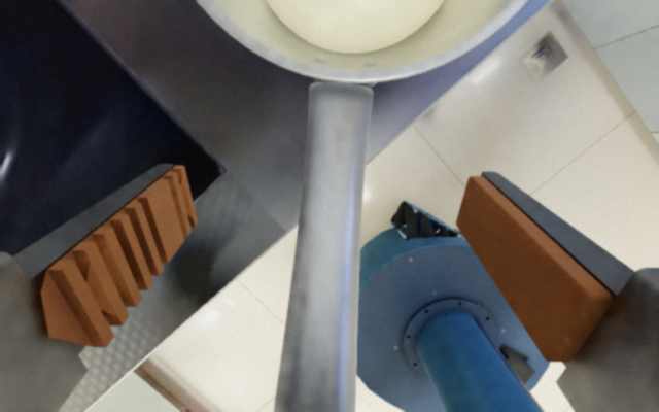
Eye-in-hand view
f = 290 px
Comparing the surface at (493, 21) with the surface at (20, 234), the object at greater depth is the surface at (20, 234).
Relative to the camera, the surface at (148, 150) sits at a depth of 20.1 cm.
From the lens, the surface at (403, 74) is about 12.6 cm away.
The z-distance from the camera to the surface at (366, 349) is 80.0 cm.
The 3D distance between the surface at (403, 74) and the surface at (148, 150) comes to 17.4 cm.
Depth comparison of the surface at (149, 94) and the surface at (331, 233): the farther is the surface at (149, 94).
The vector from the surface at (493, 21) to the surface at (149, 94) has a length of 20.1 cm.
